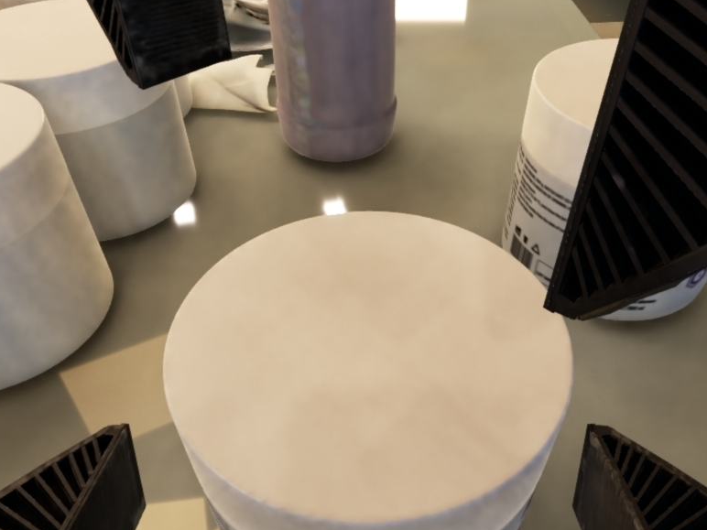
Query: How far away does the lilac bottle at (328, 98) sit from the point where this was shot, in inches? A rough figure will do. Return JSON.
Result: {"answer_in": 14}
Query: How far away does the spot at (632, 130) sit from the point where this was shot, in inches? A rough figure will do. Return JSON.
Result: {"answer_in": 3}
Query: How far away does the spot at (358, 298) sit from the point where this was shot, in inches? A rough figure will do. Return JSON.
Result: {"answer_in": 6}
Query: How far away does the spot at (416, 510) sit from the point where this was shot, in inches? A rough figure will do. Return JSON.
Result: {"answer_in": 4}
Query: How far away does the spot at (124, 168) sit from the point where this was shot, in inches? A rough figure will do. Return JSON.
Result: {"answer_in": 12}
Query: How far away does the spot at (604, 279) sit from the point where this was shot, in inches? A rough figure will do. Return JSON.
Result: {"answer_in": 3}
